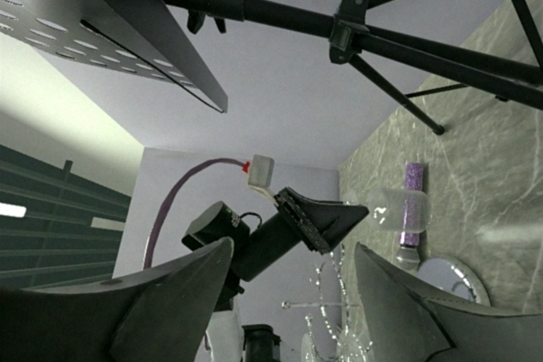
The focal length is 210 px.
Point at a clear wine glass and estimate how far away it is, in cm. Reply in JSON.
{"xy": [407, 213], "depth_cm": 29.6}
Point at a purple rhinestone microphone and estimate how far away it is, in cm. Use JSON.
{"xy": [409, 184], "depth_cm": 47.1}
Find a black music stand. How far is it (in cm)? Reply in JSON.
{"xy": [136, 28], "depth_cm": 11.2}
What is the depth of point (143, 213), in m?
0.83
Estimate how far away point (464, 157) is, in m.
0.38
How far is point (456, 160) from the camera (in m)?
0.40
